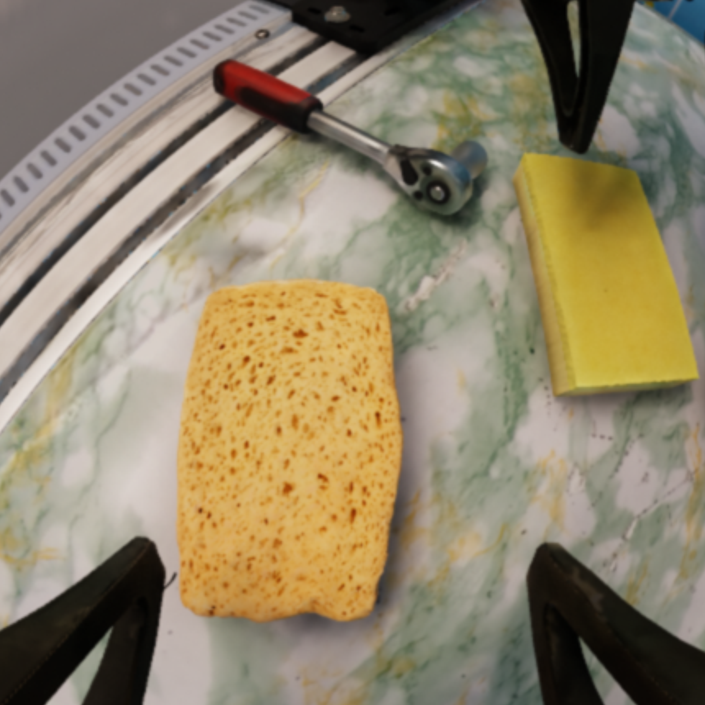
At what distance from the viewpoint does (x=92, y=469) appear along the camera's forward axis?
0.160 meters

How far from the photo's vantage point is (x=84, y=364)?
17.3 centimetres

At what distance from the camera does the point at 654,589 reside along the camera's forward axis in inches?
6.09

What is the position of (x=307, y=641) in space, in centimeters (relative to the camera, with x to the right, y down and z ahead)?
(-1.7, 10.6, 14.6)

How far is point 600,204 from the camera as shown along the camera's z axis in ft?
0.619

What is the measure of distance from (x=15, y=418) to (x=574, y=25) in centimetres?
45.0

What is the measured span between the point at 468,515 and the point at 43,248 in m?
0.226

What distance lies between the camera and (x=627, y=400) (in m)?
0.181

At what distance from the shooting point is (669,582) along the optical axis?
15.5 centimetres

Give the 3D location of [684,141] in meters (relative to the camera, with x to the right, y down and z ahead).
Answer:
(0.232, -0.145, 0.241)

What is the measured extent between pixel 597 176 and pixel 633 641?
20.7cm

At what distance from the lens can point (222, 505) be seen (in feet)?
0.430

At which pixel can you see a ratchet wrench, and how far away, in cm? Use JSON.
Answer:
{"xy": [276, 104], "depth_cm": 20.0}

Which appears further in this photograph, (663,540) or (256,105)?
(256,105)

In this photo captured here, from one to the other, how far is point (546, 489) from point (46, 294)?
0.233 meters

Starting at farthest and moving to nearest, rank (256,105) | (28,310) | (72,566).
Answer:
1. (256,105)
2. (28,310)
3. (72,566)

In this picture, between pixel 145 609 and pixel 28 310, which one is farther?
pixel 28 310

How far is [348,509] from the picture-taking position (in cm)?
13.4
